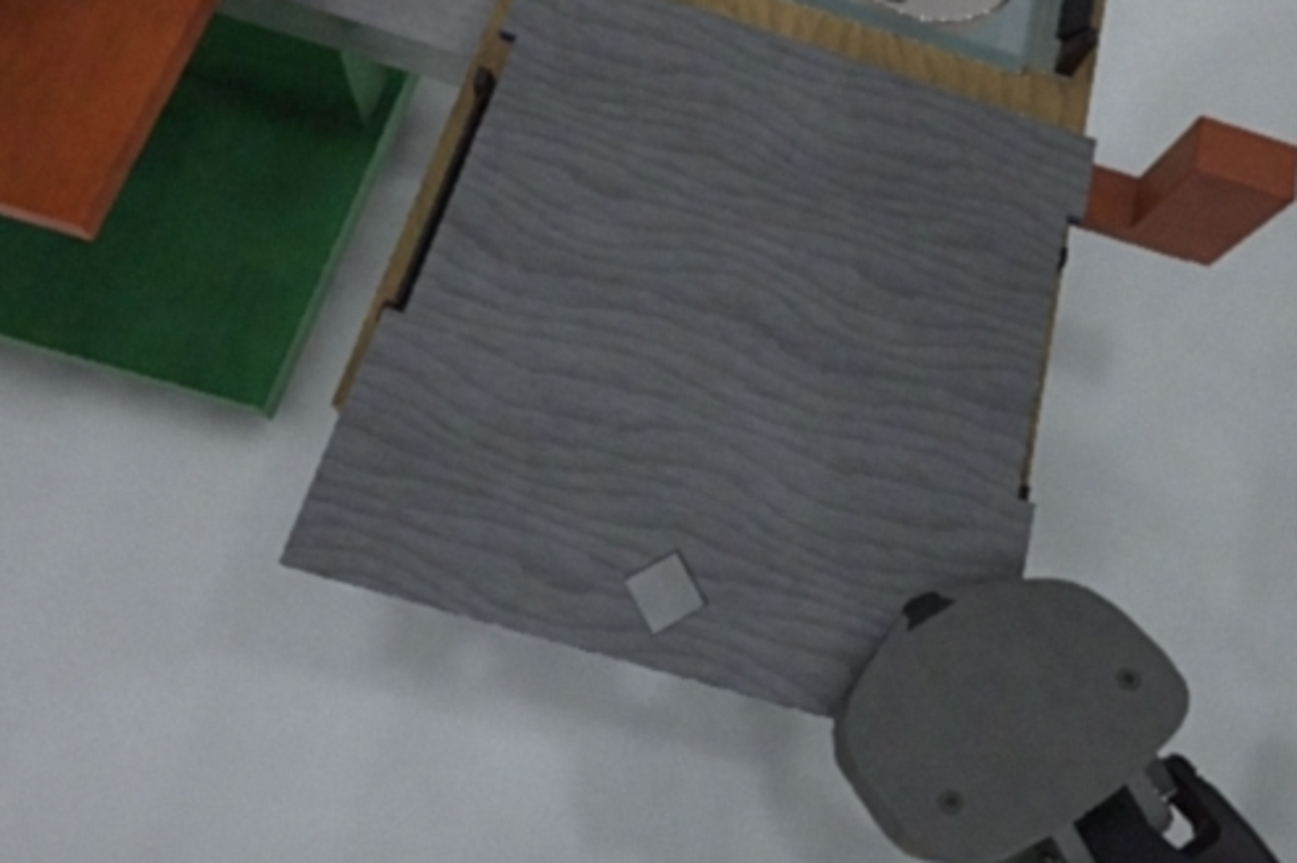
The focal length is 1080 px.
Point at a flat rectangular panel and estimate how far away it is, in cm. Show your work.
Location: (495, 451)
Endpoints: (423, 264), (1023, 461)
Span in pixels = √((1023 - 423)² + (461 - 264)²) = 632 px
True span ≈ 12.8 cm
Distance = focal length × true span / span in pixels = 1080 × 12.8 / 632 = 21.9 cm
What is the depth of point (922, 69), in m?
0.278
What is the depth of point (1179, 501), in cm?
33.5
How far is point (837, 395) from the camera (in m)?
0.220
